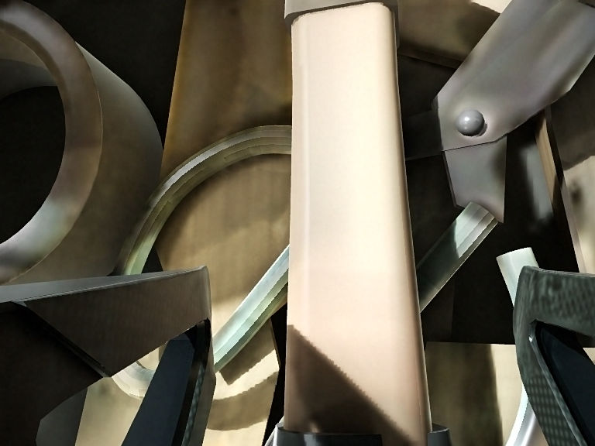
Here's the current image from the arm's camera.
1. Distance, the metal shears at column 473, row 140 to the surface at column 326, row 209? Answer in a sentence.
The distance is about 2.2 inches.
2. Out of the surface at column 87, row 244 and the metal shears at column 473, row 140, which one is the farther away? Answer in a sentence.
The more distant is the surface at column 87, row 244.
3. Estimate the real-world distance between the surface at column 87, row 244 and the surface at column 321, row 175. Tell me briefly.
Roughly 3.7 inches.
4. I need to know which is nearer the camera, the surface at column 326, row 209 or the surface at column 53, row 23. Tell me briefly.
The surface at column 326, row 209.
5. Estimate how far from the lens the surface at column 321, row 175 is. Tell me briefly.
4.5 inches from the camera.
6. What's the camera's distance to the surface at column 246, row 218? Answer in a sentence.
It's about 6.4 inches away.
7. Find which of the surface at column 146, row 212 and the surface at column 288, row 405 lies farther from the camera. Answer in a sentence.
My answer is the surface at column 146, row 212.
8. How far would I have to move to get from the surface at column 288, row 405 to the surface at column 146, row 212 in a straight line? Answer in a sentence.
I get 3.4 inches.
